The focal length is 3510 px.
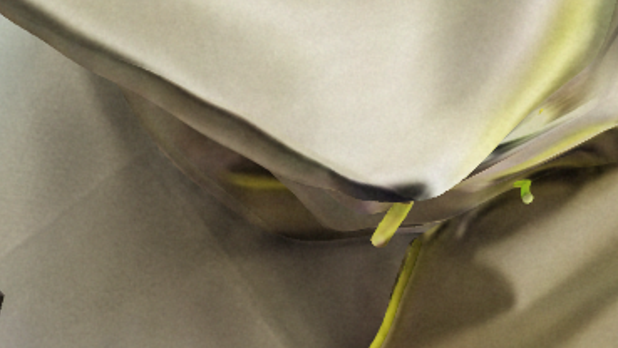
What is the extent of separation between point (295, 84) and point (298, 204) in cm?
24.5

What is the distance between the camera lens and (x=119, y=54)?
176.3 cm

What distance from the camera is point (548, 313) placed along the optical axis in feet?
6.208

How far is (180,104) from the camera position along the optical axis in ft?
5.774

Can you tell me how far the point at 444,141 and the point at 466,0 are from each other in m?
0.083

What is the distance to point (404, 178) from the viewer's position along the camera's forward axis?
1.702 meters

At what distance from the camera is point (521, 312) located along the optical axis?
74.39 inches

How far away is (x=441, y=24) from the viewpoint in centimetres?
174.7

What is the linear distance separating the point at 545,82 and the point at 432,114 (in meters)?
0.060

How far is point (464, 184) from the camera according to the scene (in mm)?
1844

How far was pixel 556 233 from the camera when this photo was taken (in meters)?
1.908

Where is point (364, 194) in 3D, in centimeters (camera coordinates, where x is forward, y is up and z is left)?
(172.3, -1.0, -2.7)

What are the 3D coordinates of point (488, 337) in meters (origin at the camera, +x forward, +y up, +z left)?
(1.896, -0.088, -0.097)

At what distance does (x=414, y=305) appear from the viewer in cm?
192.3

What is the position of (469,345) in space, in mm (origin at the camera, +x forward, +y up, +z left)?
(1900, -93, -87)
